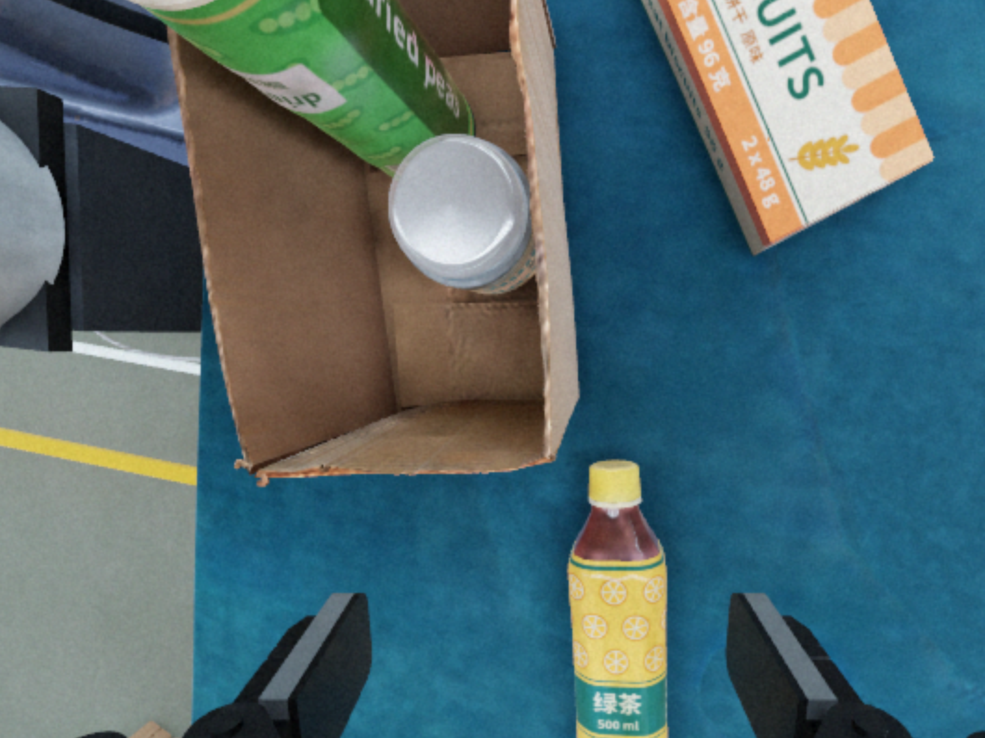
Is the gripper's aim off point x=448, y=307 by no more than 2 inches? No.
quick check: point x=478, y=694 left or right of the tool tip Left, no doubt.
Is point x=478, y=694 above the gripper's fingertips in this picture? No.
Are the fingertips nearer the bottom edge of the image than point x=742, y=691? No.
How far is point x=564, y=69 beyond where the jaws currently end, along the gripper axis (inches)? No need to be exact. 10 inches from the fingertips.
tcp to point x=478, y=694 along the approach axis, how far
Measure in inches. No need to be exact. Point x=478, y=694: 9 inches.
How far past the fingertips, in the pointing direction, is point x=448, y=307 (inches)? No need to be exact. 10 inches or so.
